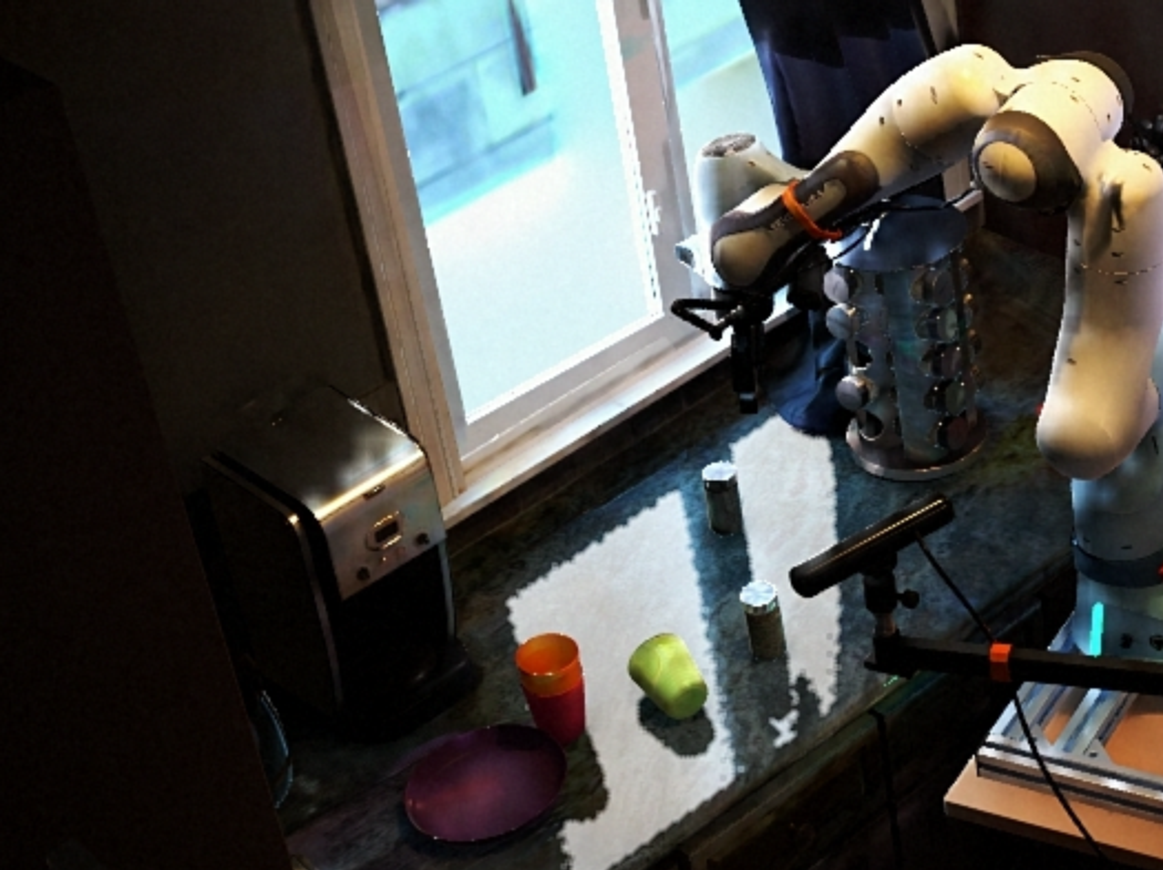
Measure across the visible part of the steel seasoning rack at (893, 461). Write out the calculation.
Physical span ≈ 16.3 cm
Edge pixels: (846, 352), (967, 341)
Apparent span = √((967 − 846)² + (352 − 341)²) = 121 px
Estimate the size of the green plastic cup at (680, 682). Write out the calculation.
Physical span ≈ 10.5 cm
Edge pixels: (642, 644), (704, 706)
Apparent span = √((704 − 642)² + (706 − 644)²) = 88 px
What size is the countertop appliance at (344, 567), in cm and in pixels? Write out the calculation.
Physical span ≈ 42.5 cm
Edge pixels: (296, 401), (394, 739)
Apparent span = √((394 − 296)² + (739 − 401)²) = 352 px
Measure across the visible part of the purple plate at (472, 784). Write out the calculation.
Physical span ≈ 19.7 cm
Edge pixels: (412, 823), (562, 748)
Apparent span = √((562 − 412)² + (823 − 748)²) = 168 px
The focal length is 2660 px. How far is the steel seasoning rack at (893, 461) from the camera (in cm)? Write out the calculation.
Distance = focal length × physical span / apparent span = 2660 × 16.3 / 121 = 358.3 cm
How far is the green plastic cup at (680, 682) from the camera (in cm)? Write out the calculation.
Distance = focal length × physical span / apparent span = 2660 × 10.5 / 88 = 317.4 cm
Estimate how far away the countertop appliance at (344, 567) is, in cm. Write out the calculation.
Distance = focal length × physical span / apparent span = 2660 × 42.5 / 352 = 321.2 cm
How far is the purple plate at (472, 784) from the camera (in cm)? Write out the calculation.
Distance = focal length × physical span / apparent span = 2660 × 19.7 / 168 = 311.9 cm
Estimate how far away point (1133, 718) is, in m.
3.091
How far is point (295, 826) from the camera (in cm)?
312.4
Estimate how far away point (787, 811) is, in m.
3.190
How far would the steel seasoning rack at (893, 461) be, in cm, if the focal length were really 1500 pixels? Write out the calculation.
Distance = focal length × physical span / apparent span = 1500 × 16.3 / 121 = 202.1 cm
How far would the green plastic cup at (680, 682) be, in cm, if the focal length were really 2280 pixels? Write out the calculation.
Distance = focal length × physical span / apparent span = 2280 × 10.5 / 88 = 272.0 cm
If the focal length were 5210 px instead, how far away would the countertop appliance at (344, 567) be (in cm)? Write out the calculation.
Distance = focal length × physical span / apparent span = 5210 × 42.5 / 352 = 629.0 cm
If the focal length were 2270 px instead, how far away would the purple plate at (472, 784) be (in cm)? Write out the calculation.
Distance = focal length × physical span / apparent span = 2270 × 19.7 / 168 = 266.2 cm
